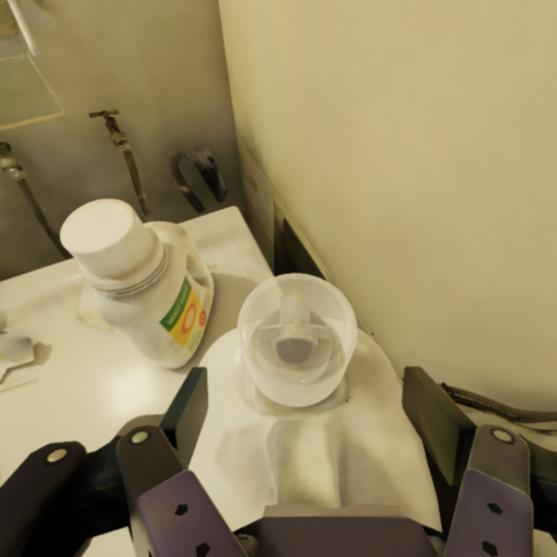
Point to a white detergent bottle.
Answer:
[168, 336]

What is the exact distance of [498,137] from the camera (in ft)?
0.59

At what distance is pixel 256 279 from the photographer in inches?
18.07

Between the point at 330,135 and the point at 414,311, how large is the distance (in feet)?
0.76

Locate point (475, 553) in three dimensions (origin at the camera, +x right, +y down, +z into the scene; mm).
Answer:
(33, 46, 50)

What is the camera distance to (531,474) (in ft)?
0.24

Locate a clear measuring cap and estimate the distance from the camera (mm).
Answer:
(320, 336), 142 mm

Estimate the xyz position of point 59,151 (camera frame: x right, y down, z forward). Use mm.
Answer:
(-446, -260, 580)

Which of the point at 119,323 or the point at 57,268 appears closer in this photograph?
the point at 119,323

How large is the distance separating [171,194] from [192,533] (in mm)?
820

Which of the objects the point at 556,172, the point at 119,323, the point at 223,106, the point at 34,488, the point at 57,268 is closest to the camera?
the point at 34,488

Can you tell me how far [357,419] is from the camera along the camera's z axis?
0.18m

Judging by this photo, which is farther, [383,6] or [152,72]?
[152,72]

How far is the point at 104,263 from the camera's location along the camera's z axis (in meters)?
0.23

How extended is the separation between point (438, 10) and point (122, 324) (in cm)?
34.6

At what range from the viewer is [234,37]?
501mm

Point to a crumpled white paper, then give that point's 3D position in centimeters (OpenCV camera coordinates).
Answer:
(18, 347), at (-35.5, 9.3, 39.4)

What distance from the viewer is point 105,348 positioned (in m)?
0.41

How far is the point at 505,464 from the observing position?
71 millimetres

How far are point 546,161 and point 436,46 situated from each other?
107 mm
